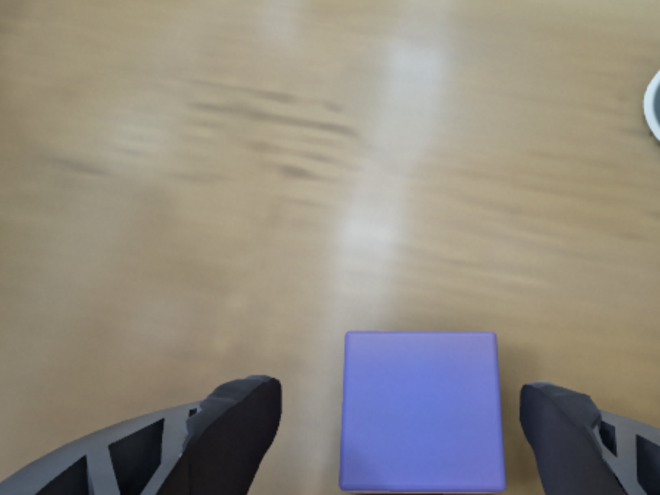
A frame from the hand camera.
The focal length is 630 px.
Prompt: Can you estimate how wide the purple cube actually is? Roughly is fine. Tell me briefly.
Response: Maybe 3 cm.

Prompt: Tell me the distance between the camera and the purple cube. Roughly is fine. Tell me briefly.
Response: 11 cm or so.

